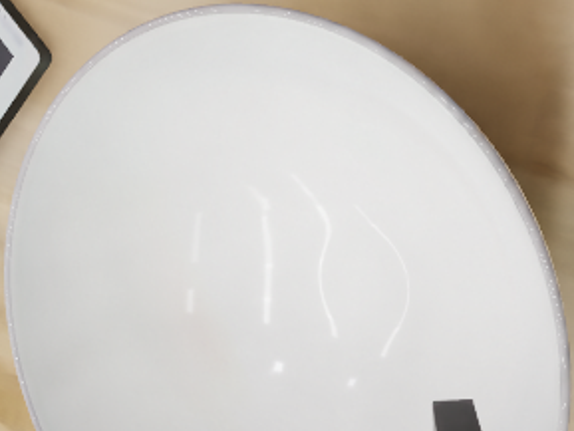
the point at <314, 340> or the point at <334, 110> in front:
point at <334, 110>
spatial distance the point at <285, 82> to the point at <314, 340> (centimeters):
9.5
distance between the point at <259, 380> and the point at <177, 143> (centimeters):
8.5
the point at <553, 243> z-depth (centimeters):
27.3
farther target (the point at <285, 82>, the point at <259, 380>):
point at <259, 380>
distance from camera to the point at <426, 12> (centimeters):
28.3
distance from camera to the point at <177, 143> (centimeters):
28.8
